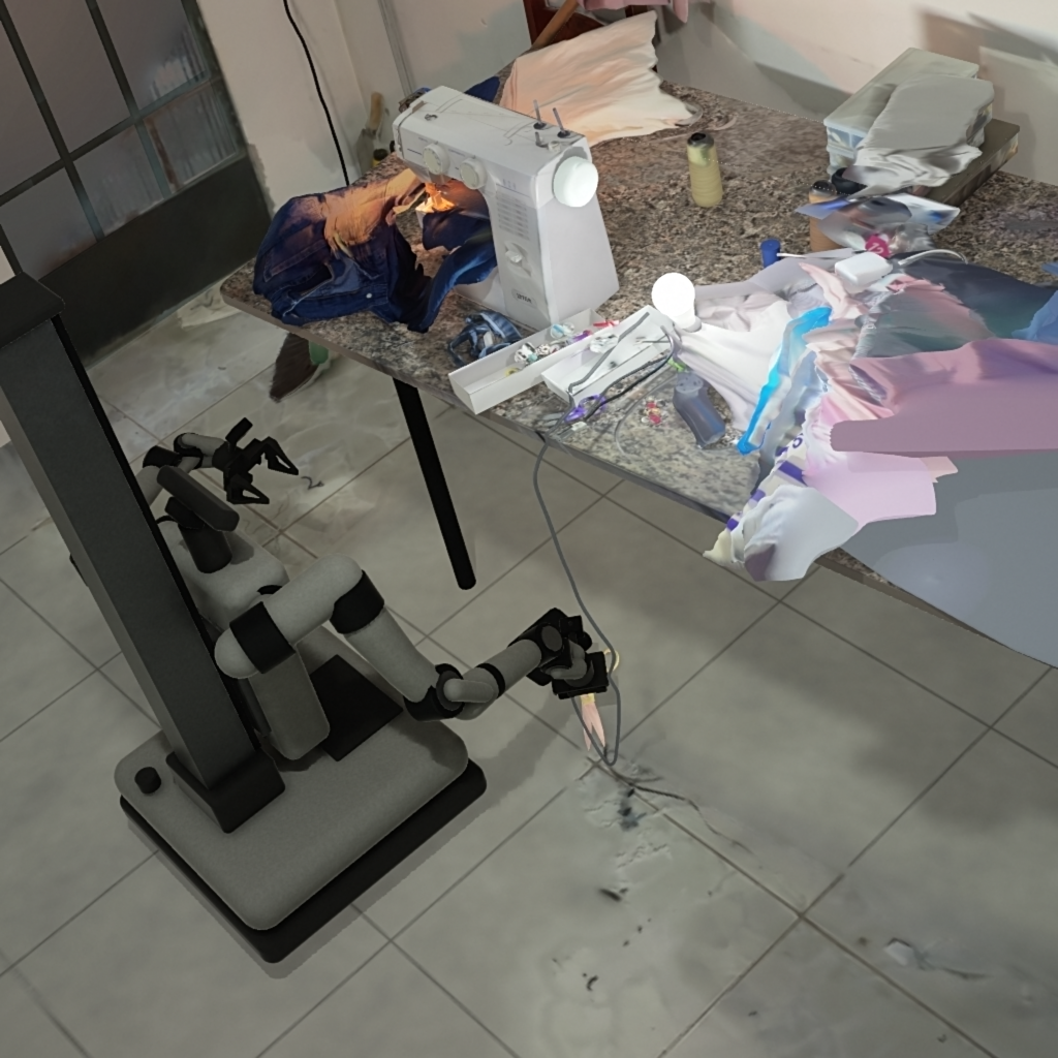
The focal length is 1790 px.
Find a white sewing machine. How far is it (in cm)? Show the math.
Pixel: (506, 168)
Endpoints: (475, 97), (550, 326)
Size in pixels = sqrt((550 - 475)**2 + (326 - 97)**2) = 241 px
True size ~ 36.7 cm
Depth = focal length * true size / size in pixels = 1790 * 36.7 / 241 = 272.6 cm
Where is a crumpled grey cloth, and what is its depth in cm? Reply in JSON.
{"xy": [924, 121], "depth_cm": 267.5}
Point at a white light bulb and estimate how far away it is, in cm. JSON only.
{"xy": [672, 299], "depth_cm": 246.7}
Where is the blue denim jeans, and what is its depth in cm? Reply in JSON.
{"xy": [344, 239], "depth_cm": 293.0}
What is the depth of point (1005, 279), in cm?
244.7
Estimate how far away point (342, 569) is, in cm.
269.5
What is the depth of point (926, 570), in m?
2.233
